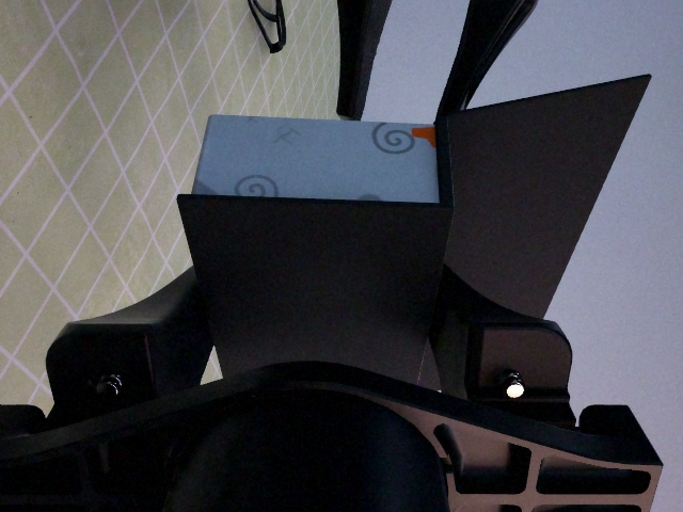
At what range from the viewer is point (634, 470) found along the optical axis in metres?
0.140

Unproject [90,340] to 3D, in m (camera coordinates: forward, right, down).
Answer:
(0.145, -0.055, 0.019)

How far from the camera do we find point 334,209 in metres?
0.159

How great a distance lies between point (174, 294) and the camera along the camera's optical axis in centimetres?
18.2

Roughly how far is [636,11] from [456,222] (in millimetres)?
1289

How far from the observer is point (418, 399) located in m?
0.129

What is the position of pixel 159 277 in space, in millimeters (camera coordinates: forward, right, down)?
(543, -150, 18)

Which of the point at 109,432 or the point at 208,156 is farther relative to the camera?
the point at 208,156

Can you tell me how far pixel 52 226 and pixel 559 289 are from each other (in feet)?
2.433

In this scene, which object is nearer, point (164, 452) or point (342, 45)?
point (164, 452)

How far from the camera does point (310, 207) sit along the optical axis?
0.159 meters

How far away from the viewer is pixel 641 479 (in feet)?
0.456

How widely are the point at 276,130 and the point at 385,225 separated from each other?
4.1 centimetres

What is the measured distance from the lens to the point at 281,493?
10.3cm

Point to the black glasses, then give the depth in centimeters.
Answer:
[274,48], 65.2 centimeters

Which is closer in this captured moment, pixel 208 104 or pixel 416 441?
pixel 416 441

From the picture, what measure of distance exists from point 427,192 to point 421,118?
3.297 feet

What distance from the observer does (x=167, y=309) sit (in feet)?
0.554
